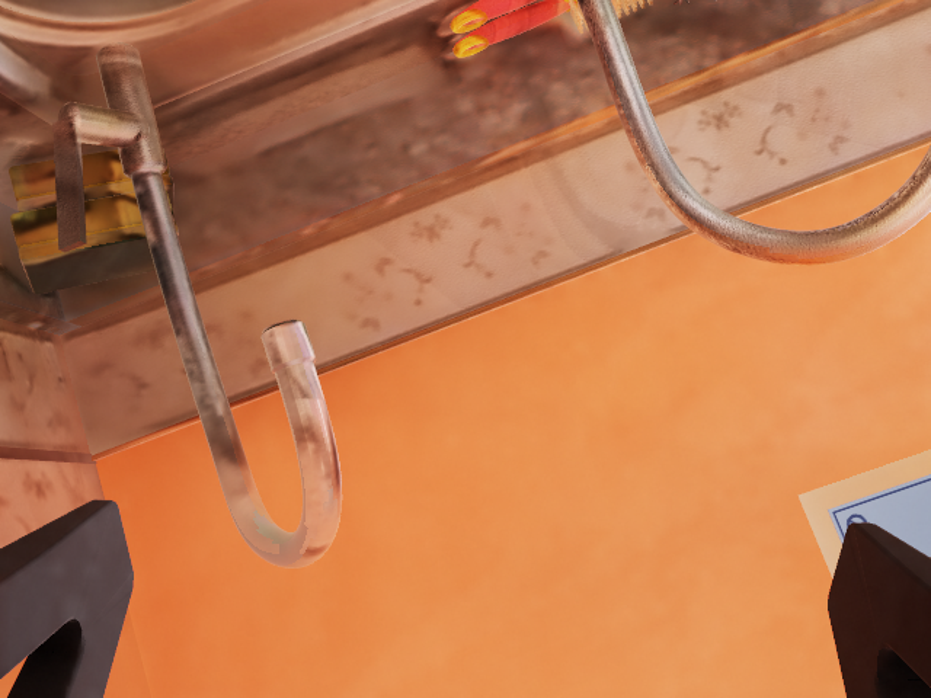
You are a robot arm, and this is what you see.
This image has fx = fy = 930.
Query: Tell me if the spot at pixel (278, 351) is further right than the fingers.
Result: No
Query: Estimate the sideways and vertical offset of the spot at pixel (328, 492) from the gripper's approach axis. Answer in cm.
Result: Left by 7.4 cm, then down by 19.4 cm
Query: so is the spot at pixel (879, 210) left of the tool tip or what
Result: No
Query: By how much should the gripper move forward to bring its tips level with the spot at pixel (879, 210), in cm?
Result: 34.4 cm
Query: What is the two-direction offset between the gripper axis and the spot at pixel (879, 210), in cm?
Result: Right by 18.8 cm, then down by 8.9 cm
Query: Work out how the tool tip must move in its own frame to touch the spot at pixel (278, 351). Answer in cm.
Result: Left by 9.8 cm, then down by 13.6 cm, then forward by 27.7 cm
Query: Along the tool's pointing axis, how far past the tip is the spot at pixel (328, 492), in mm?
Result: 248 mm
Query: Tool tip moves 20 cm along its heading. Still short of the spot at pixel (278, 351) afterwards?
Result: Yes
